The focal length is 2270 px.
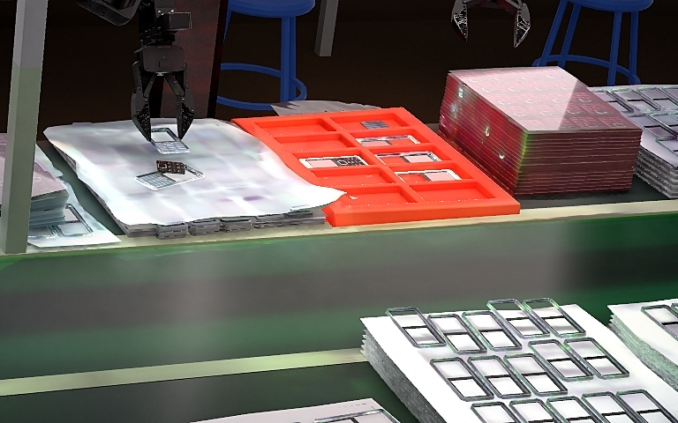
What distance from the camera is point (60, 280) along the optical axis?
3695 mm

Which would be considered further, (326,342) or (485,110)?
(485,110)

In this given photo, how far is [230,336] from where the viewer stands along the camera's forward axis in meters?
3.593

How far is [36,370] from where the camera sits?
11.152 feet

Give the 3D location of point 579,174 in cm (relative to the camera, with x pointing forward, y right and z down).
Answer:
(432.8, 45.8, -7.0)

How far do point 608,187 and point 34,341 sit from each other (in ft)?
4.419

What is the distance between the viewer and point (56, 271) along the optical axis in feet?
12.216

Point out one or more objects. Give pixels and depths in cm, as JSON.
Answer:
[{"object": "phone housing", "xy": [170, 137], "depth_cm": 412.9}, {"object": "white foam liner", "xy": [250, 172], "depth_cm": 414.4}, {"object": "red tray", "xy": [471, 198], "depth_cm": 422.3}, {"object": "grey metal post", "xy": [26, 117], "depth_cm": 365.8}]

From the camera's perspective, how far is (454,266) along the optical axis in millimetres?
3959

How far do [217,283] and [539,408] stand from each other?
0.650m

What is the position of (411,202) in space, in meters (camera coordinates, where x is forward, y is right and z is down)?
(4.150, 0.133, -0.017)

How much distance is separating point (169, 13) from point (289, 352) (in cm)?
74.3

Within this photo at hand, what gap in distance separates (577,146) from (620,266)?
327mm

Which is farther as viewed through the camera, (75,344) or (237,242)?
(237,242)

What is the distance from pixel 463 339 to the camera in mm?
3561

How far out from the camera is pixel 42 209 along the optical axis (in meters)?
3.821

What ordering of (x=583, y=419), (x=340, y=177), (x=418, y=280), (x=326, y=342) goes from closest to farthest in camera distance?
(x=583, y=419), (x=326, y=342), (x=418, y=280), (x=340, y=177)

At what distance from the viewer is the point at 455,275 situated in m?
3.926
